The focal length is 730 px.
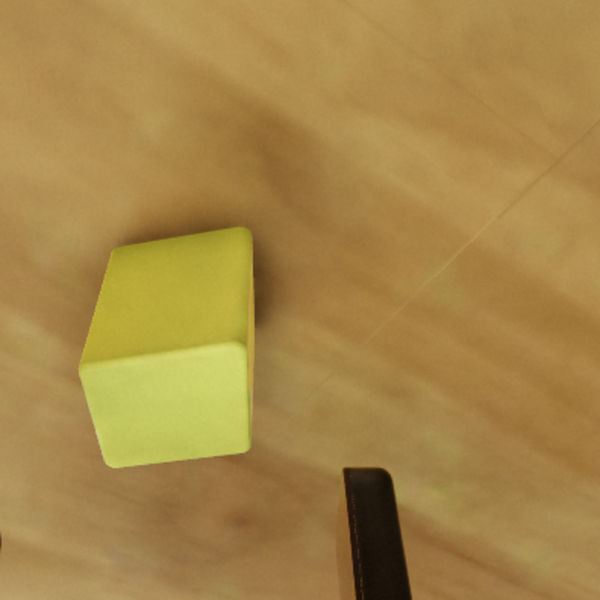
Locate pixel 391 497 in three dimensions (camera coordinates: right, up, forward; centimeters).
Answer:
(1.3, -2.7, 10.1)

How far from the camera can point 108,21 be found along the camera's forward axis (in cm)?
11.9

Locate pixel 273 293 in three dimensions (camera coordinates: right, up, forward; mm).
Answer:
(-6, 1, 156)

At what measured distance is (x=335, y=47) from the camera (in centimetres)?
12.3

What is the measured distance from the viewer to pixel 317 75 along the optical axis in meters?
0.126

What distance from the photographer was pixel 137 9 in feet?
0.388

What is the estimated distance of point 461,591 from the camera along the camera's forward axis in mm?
236

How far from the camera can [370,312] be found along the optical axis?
16.0 centimetres

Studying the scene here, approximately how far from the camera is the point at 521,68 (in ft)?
0.414

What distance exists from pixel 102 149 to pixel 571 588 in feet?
0.656

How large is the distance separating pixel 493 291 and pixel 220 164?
0.209ft

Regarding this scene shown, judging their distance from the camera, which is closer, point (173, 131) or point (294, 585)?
point (173, 131)

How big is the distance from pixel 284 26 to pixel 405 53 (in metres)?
0.021

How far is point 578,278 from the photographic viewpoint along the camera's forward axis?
155mm

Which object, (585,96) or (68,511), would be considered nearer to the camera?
(585,96)

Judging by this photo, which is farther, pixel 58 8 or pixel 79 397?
pixel 79 397

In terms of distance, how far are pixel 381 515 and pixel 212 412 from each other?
0.041 meters
